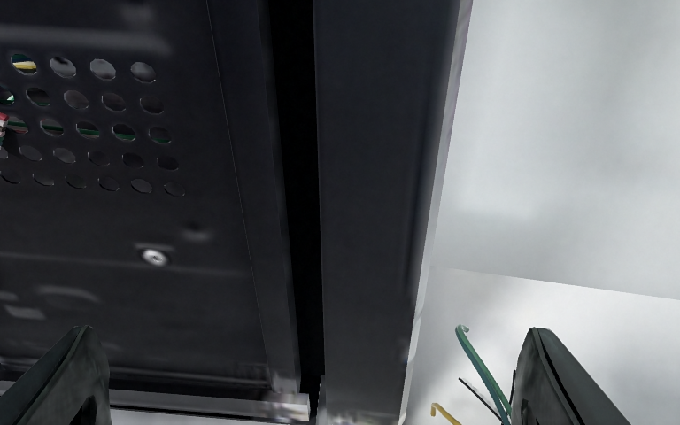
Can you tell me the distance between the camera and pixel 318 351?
0.215 metres

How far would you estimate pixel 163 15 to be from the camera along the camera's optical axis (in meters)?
0.110

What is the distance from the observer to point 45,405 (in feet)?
0.303

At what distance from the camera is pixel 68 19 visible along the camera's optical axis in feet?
0.371

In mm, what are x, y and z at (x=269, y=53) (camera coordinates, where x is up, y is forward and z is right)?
(31, 119, -14)

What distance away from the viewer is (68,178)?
0.982 ft

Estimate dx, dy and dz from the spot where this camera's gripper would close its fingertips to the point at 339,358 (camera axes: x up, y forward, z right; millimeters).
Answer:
(-17, 70, 6)

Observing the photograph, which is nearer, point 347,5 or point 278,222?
point 347,5

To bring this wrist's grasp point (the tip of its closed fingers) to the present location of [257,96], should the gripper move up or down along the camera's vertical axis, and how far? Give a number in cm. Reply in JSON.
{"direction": "up", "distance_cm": 4.8}

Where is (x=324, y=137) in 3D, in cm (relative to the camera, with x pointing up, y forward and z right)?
(1.5, 11.9, -0.3)

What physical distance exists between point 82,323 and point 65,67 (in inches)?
3.16

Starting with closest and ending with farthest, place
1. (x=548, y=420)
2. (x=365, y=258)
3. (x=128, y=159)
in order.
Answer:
(x=548, y=420), (x=365, y=258), (x=128, y=159)

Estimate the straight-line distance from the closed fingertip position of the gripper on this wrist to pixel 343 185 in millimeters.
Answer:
35

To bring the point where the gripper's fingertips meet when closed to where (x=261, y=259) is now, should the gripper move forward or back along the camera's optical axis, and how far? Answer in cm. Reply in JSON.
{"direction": "forward", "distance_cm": 4.3}

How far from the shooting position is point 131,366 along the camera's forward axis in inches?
8.50

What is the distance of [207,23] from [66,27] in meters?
0.027

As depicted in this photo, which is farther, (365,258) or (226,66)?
(365,258)

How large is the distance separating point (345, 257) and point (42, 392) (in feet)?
0.237

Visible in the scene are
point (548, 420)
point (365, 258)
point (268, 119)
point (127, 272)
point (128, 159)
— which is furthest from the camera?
point (128, 159)

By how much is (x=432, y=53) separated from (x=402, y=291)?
0.228 ft

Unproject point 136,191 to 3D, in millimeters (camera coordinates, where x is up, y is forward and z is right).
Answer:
(5, 147, -49)

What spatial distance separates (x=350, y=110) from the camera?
4.43 inches

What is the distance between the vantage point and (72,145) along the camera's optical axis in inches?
5.41

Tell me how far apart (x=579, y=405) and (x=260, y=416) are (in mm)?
152

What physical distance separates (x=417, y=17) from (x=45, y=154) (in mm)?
93

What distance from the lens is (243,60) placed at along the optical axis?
0.366 feet

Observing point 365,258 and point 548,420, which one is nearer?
point 548,420
